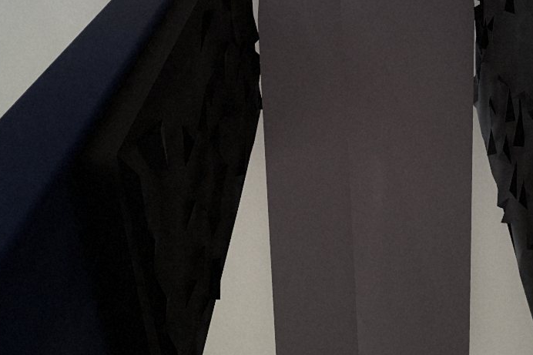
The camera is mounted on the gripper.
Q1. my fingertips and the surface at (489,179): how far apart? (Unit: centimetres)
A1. About 5.0 cm straight-line.

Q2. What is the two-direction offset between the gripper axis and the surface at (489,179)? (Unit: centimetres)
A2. It's 2.2 cm right and 4.0 cm down in the gripper's frame.

